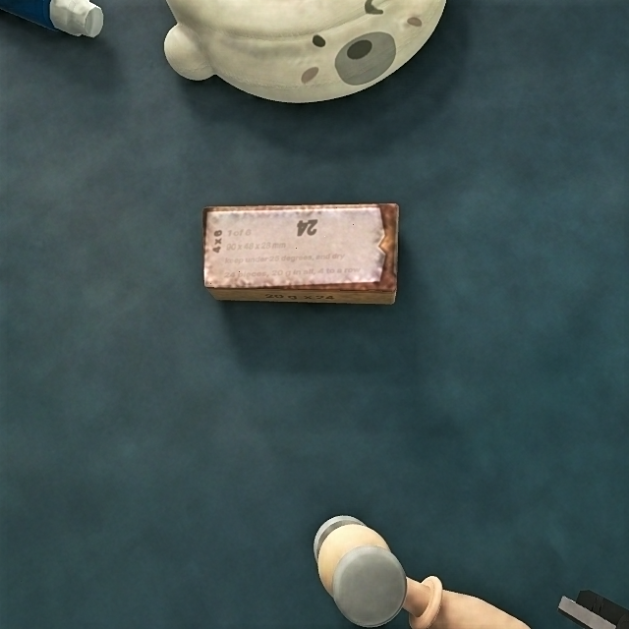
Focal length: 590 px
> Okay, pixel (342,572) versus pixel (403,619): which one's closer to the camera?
Pixel (342,572)
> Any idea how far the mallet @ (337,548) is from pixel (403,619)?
76 mm
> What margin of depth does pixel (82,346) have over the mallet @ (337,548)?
96 mm
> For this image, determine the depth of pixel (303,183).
392 mm
